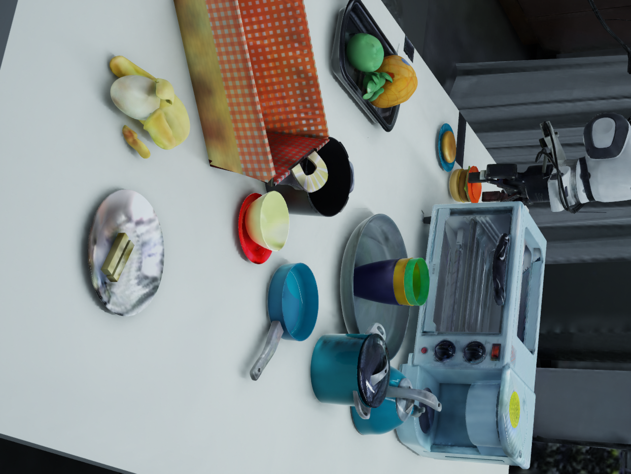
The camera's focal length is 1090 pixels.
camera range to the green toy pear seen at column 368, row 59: 1.77 metres
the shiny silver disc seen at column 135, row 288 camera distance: 1.25 metres
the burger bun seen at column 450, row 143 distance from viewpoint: 2.19 metres
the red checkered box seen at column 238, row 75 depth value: 1.32 metres
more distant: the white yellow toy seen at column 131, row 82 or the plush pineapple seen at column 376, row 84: The plush pineapple
